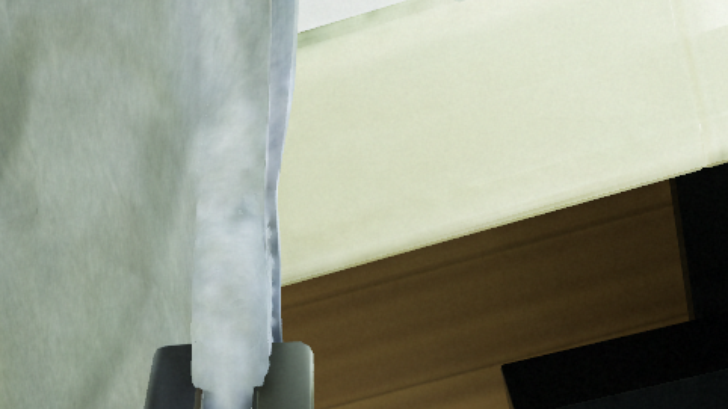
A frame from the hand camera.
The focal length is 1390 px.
Operator: From the camera's point of view, is point x=539, y=80 more than 72 centimeters away? Reply YES or NO.
Robot: NO
Operator: Point x=194, y=47: more than 8 centimeters from the lens or not? Reply YES or NO.
Robot: YES
Operator: What is the depth value of point x=260, y=178?
Robot: 16.6 centimeters
